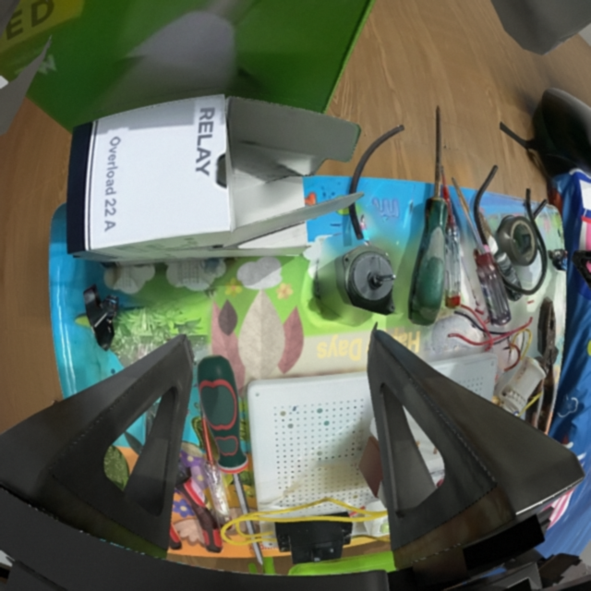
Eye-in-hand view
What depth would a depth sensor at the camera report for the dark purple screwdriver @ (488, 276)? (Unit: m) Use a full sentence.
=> The distance from the camera to the dark purple screwdriver @ (488, 276) comes out to 0.23 m.
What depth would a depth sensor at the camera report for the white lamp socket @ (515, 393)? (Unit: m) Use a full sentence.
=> The distance from the camera to the white lamp socket @ (515, 393) comes out to 0.23 m.
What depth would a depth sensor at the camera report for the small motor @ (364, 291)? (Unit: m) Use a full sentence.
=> The distance from the camera to the small motor @ (364, 291) comes out to 0.21 m.
